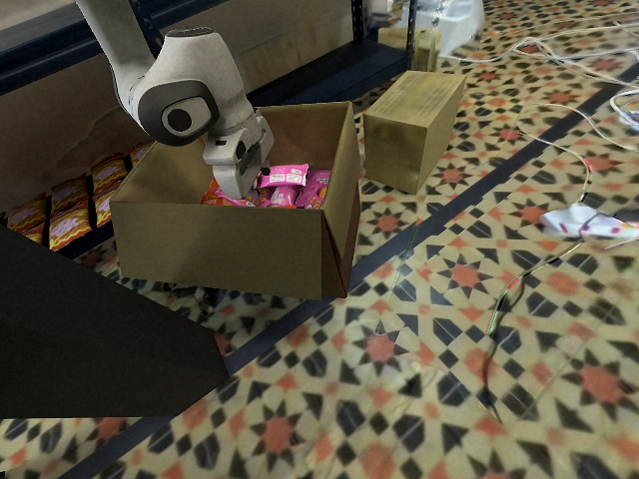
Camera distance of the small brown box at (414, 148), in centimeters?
About 69.8 cm.

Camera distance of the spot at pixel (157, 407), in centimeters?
About 51.8 cm.

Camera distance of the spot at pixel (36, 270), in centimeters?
About 31.3 cm.

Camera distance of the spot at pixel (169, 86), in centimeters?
About 35.6 cm.

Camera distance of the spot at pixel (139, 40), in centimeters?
About 39.3 cm.

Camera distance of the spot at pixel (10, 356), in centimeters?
About 27.2 cm.

